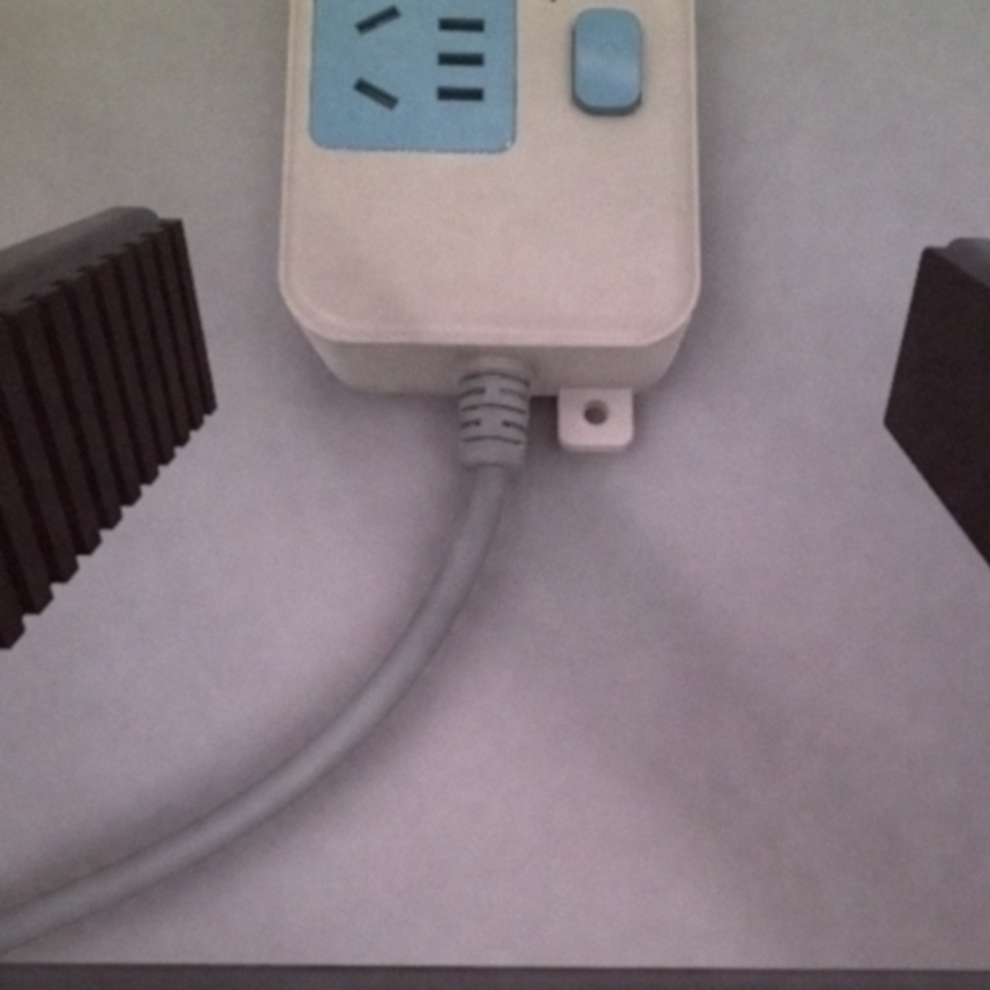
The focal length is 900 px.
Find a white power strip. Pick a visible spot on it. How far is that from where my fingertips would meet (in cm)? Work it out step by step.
Where the fingertips would meet: pixel (557, 294), depth ≈ 10.8 cm
White power strip: pixel (411, 269), depth ≈ 14.5 cm
Ahead = object depth − fingertip depth = 14.5 − 10.8 = 3.7 cm
Right of the fingertips ≈ -2.5 cm
Down from the fingertips ≈ -1.5 cm
Distance = √(ahead² + right² + down²) = √(3.7² + (-2.5)² + (-1.5)²) = 4.7 cm
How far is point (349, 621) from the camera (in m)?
0.166
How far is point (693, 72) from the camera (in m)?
0.154
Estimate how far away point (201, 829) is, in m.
0.145
